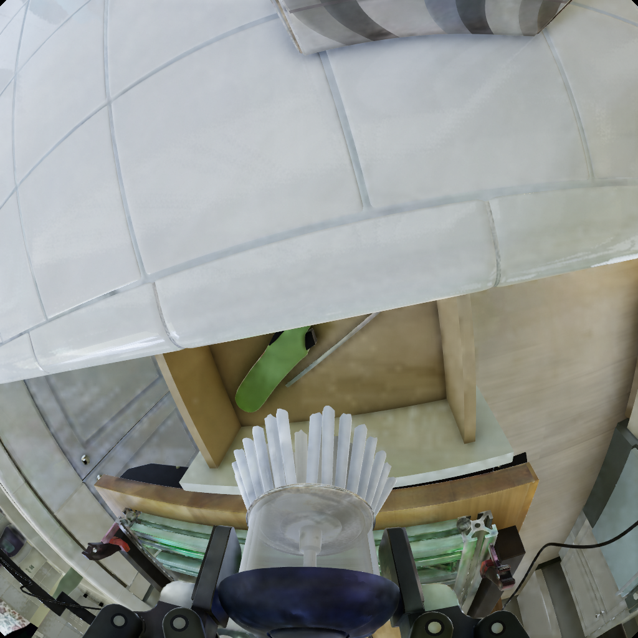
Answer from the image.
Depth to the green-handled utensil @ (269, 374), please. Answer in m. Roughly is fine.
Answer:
0.32
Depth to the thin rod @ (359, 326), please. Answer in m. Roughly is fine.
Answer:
0.31
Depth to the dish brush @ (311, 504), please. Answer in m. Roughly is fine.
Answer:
0.09
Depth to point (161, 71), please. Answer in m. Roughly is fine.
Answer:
0.10
